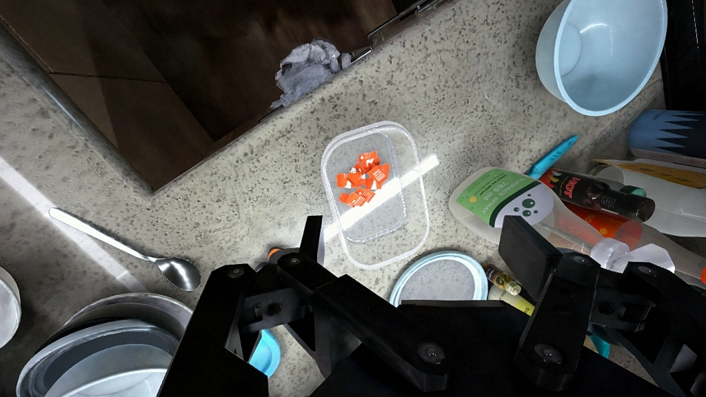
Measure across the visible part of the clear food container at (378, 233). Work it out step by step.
Physical size ≈ 13.0 cm
Edge pixels: (330, 208), (423, 182)
Size in pixels = √((423 - 330)² + (208 - 182)²) = 97 px
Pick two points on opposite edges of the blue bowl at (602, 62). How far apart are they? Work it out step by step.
Physical size ≈ 17.3 cm
Edge pixels: (535, 57), (658, 57)
Size in pixels = 658 - 535 = 123 px
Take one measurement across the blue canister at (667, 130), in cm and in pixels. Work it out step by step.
Physical size ≈ 8.6 cm
Edge pixels: (666, 161), (668, 110)
Size in pixels = √((668 - 666)² + (161 - 110)²) = 51 px
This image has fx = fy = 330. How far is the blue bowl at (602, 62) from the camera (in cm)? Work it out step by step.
Distance = focal length × physical size / size in pixels = 330 × 17.3 / 123 = 46.4 cm
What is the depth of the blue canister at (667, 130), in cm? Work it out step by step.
Distance = focal length × physical size / size in pixels = 330 × 8.6 / 51 = 55.6 cm
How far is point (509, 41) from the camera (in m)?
0.48
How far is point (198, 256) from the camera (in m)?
0.45
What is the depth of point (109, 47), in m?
0.72
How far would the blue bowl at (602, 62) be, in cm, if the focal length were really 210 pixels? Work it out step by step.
Distance = focal length × physical size / size in pixels = 210 × 17.3 / 123 = 29.5 cm
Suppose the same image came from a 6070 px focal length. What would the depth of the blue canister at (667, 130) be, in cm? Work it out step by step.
Distance = focal length × physical size / size in pixels = 6070 × 8.6 / 51 = 1023.6 cm
